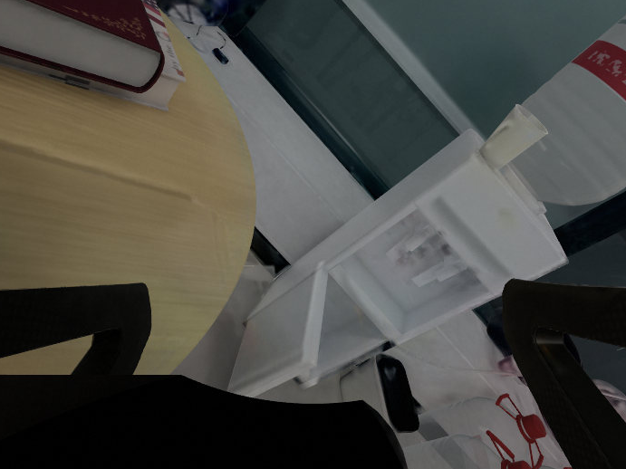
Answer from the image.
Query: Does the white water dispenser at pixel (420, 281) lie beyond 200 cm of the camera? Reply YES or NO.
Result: NO
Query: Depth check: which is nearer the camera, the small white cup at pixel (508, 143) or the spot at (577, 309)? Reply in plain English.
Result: Between the small white cup at pixel (508, 143) and the spot at (577, 309), the one more in the foreground is the spot at (577, 309).
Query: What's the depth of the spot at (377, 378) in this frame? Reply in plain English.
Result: The camera is separated from the spot at (377, 378) by 119.7 cm.
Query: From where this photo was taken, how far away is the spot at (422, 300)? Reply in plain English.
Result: The scene depth at the spot at (422, 300) is 99.8 cm.
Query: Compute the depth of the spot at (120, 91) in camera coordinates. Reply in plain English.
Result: The estimated depth of the spot at (120, 91) from the camera is 31.9 cm.
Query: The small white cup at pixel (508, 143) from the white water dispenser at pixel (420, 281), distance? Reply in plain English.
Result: Going straight from the small white cup at pixel (508, 143) to the white water dispenser at pixel (420, 281) covers 40.3 cm.
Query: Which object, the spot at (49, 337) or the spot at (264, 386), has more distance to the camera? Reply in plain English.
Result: Given the spot at (49, 337) and the spot at (264, 386), the farther one from the lens is the spot at (264, 386).
